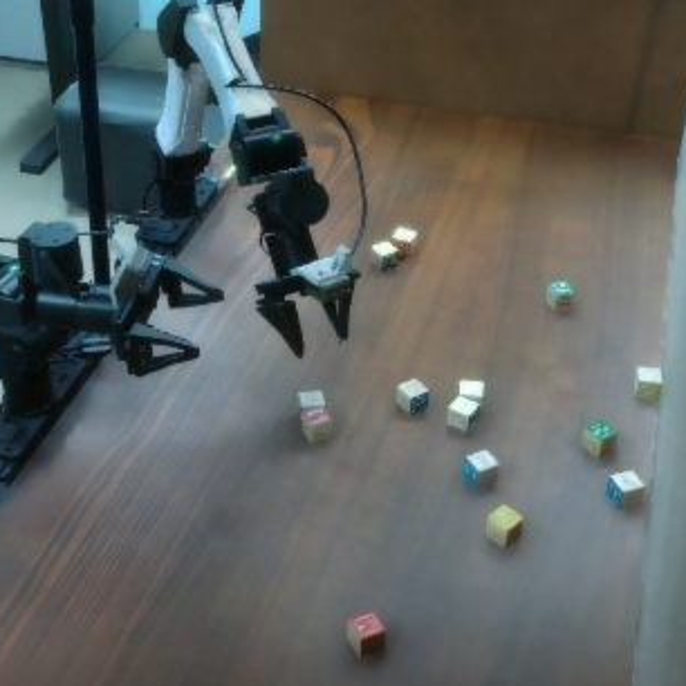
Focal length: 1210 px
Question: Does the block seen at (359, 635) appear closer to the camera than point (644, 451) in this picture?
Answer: Yes

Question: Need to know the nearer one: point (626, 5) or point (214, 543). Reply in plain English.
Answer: Comparing point (626, 5) with point (214, 543), the nearer to the camera is point (214, 543).

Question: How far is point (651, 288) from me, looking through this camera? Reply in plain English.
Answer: From the viewpoint of this photo, point (651, 288) is 1.84 metres away.

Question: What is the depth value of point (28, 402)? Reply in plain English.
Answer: From the viewpoint of this photo, point (28, 402) is 1.50 metres away.

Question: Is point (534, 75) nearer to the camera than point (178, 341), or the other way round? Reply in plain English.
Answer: Of point (178, 341) and point (534, 75), the lower depth value goes to point (178, 341).

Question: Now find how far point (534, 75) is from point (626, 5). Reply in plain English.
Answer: The estimated distance from point (534, 75) to point (626, 5) is 0.20 metres.

